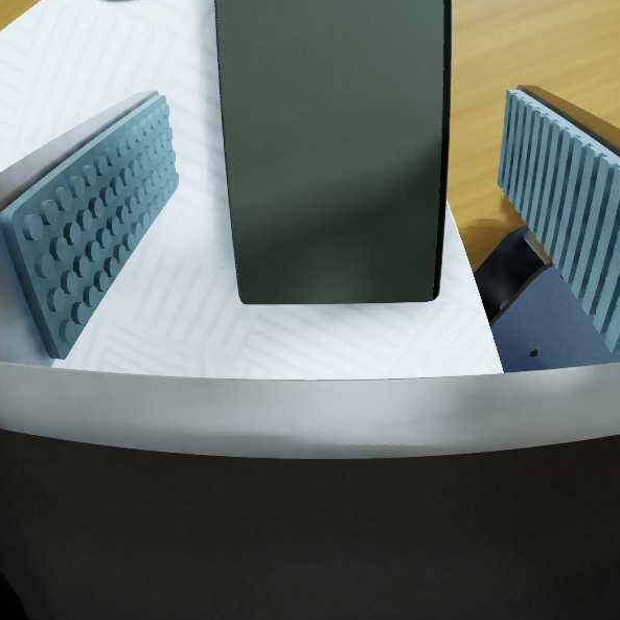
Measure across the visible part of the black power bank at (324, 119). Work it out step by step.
Real size ≈ 4.9 cm
Endpoints: (221, 121), (450, 118)
Size in pixels = sqrt((450 - 221)^2 + (121 - 118)^2) = 229 px
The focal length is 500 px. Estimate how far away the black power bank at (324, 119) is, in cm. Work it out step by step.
Distance = focal length * real size / size in pixels = 500 * 4.9 / 229 = 10.7 cm
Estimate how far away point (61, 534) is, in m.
0.016
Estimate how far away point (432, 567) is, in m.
0.015
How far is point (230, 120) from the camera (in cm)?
10.5
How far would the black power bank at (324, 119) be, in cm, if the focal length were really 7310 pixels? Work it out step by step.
Distance = focal length * real size / size in pixels = 7310 * 4.9 / 229 = 156.4 cm
